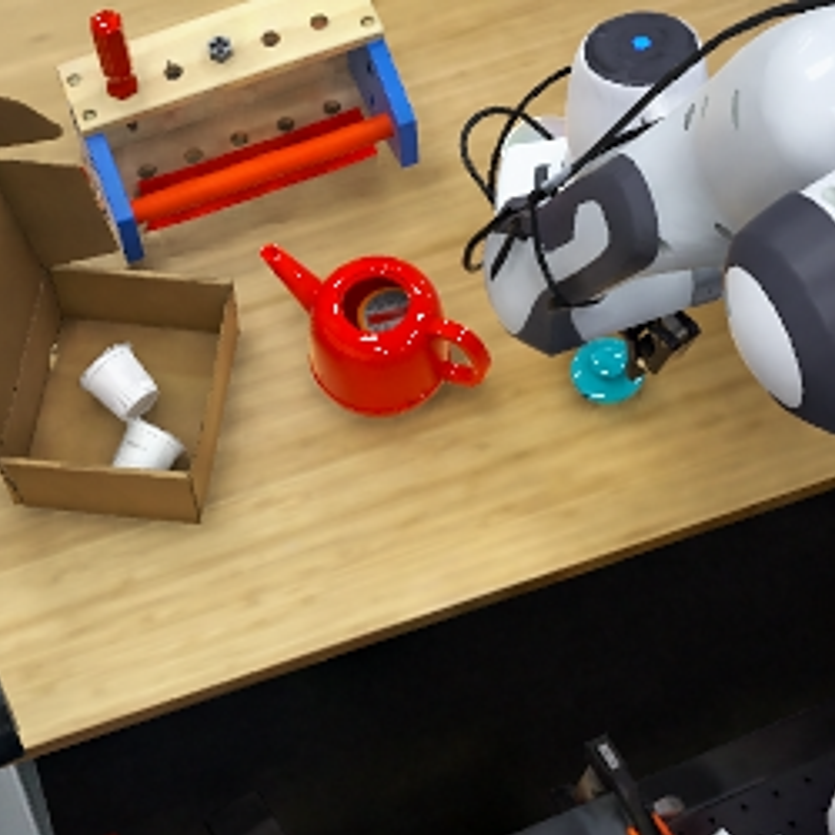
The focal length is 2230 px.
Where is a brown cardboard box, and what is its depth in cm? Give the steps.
Position in the image: (21, 222)
Edge pixels: (26, 507), (90, 189)
Span in pixels = √((90 - 26)² + (507 - 189)²) = 324 px
Actual span ≈ 24.3 cm
Distance = focal length × actual span / span in pixels = 2230 × 24.3 / 324 = 167.2 cm
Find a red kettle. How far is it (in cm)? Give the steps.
Position in the image: (392, 382)
Edge pixels: (311, 341), (436, 287)
Span in pixels = √((436 - 311)² + (341 - 287)²) = 136 px
Actual span ≈ 10.1 cm
Distance = focal length × actual span / span in pixels = 2230 × 10.1 / 136 = 165.6 cm
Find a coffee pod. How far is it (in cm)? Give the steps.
Position in the image: (115, 369)
Edge pixels: (97, 357), (149, 410)
Span in pixels = √((149 - 97)² + (410 - 357)²) = 74 px
Actual span ≈ 5.8 cm
Distance = focal length × actual span / span in pixels = 2230 × 5.8 / 74 = 174.8 cm
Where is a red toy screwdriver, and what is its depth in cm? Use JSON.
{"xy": [118, 48], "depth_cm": 166.2}
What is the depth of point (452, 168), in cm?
180.9
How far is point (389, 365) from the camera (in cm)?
164.4
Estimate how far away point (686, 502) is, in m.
1.653
